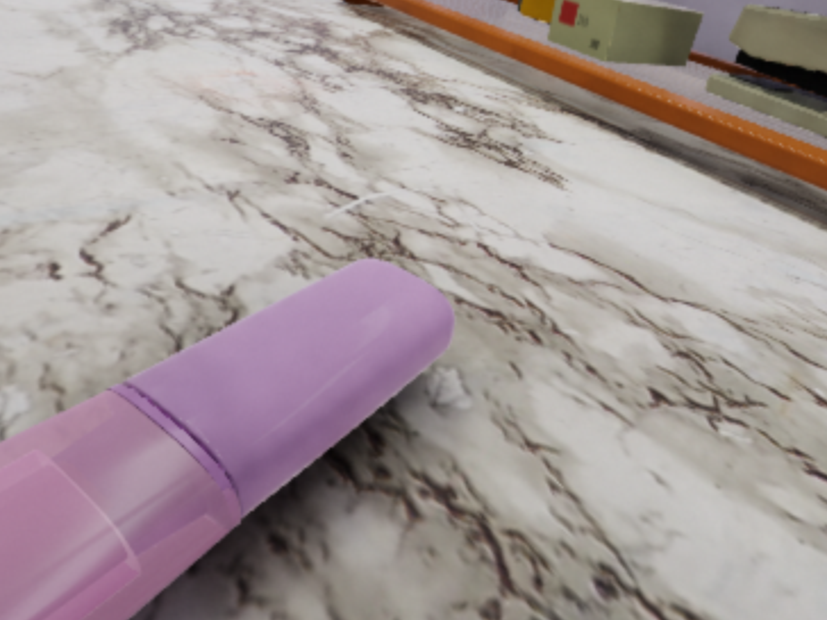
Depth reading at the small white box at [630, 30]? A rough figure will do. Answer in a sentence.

The z-distance from the camera to the small white box at [630, 30] is 33 cm.

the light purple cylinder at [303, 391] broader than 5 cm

No.

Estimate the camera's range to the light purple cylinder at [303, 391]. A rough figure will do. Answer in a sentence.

The depth at the light purple cylinder at [303, 391] is 7 cm.

